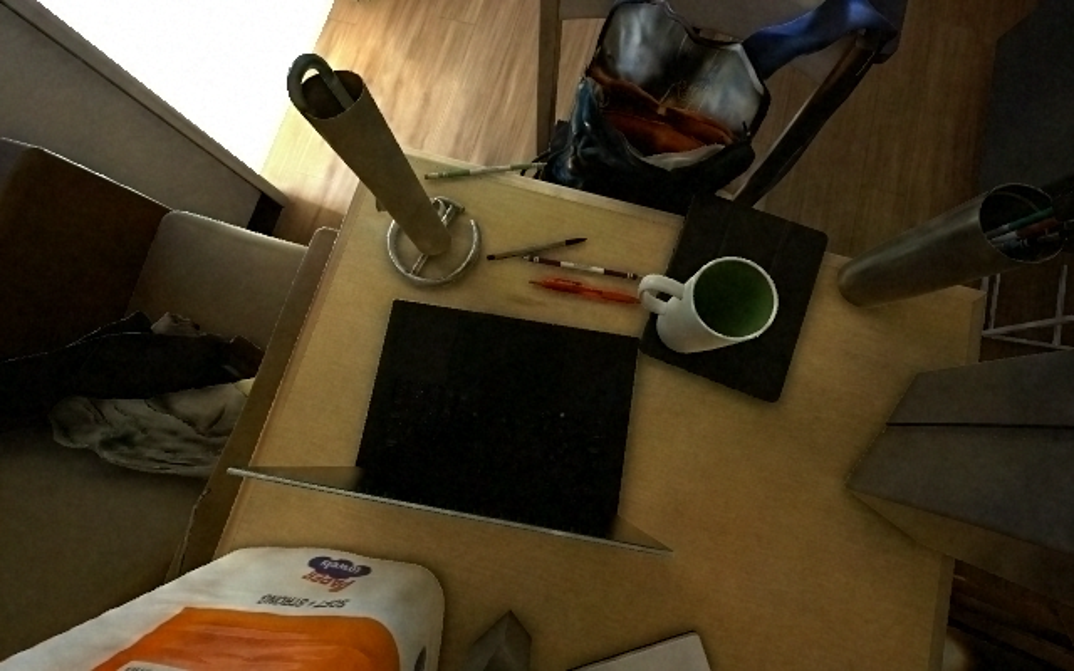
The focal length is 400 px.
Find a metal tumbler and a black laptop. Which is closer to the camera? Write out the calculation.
Metal tumbler: at (927, 267), depth: about 42.7 cm
Black laptop: at (438, 416), depth: about 52.9 cm
Comparison: 42.7 < 52.9
Closer to the camera: metal tumbler
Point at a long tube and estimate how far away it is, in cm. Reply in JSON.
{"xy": [408, 198], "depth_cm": 42.2}
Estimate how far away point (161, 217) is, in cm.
96.3
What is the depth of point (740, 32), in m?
0.577
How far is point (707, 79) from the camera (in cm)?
54.6
